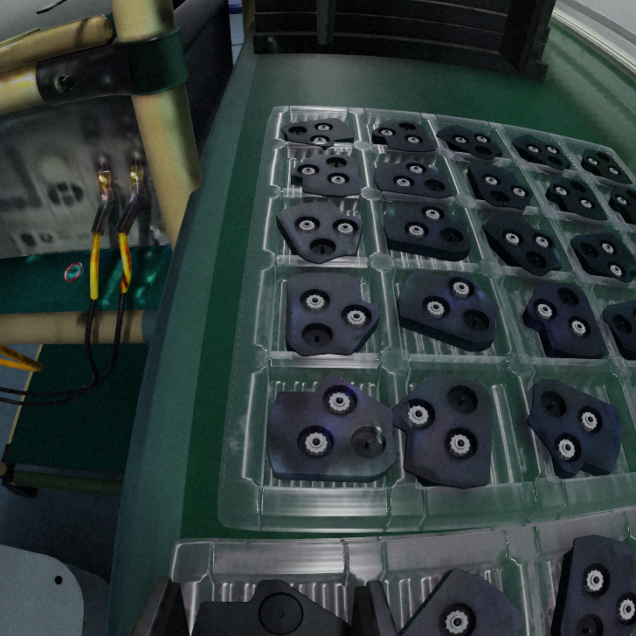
<question>Which is the more faraway one, the spot at (x=336, y=224) or the spot at (x=31, y=279)? Answer in a sentence.</question>
<answer>Comparing how far the spot at (x=336, y=224) and the spot at (x=31, y=279) are from the camera, the farther is the spot at (x=31, y=279).</answer>
<question>The spot at (x=273, y=4): more than 30cm from the lens or not? Yes or no?</question>
<answer>Yes</answer>
<question>What depth does the camera see the spot at (x=445, y=79) at? Answer in a sentence.</question>
<answer>The estimated depth of the spot at (x=445, y=79) from the camera is 41.9cm.</answer>
<question>Estimate the distance that separates the spot at (x=273, y=4) and the spot at (x=4, y=489). Answer in a sentence.</question>
<answer>The spot at (x=273, y=4) and the spot at (x=4, y=489) sit about 109.1cm from each other.</answer>
<question>Need depth of the spot at (x=573, y=190) from the camera. Answer in a sentence.</question>
<answer>From the lens, the spot at (x=573, y=190) is about 28.1cm away.</answer>
<question>I need to know: is the spot at (x=4, y=489) over 210cm from the camera? Yes or no?</question>
<answer>No</answer>
<question>Camera distance of the spot at (x=590, y=263)? Answer in a sentence.</question>
<answer>The distance from the camera to the spot at (x=590, y=263) is 23.3cm.</answer>
